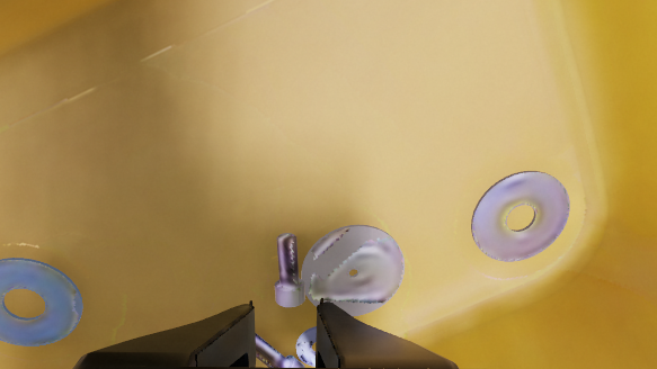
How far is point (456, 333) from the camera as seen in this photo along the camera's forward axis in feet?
0.624

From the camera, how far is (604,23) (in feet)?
0.464

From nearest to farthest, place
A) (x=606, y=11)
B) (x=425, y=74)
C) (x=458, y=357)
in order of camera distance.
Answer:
(x=606, y=11) < (x=425, y=74) < (x=458, y=357)

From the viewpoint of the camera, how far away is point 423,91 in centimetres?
16.2

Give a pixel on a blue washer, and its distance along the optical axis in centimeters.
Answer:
[64,305], 16.9 centimeters

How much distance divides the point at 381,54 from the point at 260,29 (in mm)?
33

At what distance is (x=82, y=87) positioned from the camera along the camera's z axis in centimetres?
14.7

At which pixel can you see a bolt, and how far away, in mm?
(293, 287), 172 mm

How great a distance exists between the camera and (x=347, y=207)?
0.566 feet

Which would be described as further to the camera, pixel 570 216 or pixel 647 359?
pixel 570 216

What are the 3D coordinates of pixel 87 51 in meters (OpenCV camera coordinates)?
(-0.063, -0.034, 0.144)

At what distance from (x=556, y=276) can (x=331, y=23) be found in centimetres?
11.4

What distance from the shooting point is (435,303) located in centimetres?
19.1

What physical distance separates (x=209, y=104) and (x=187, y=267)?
0.173 feet

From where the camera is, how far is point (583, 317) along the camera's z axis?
17.7cm

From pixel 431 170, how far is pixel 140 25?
0.301ft

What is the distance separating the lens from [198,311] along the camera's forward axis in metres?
0.179

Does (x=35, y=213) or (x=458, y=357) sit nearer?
(x=35, y=213)

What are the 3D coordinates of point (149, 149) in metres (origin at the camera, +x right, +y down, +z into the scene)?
(-0.051, -0.010, 0.156)
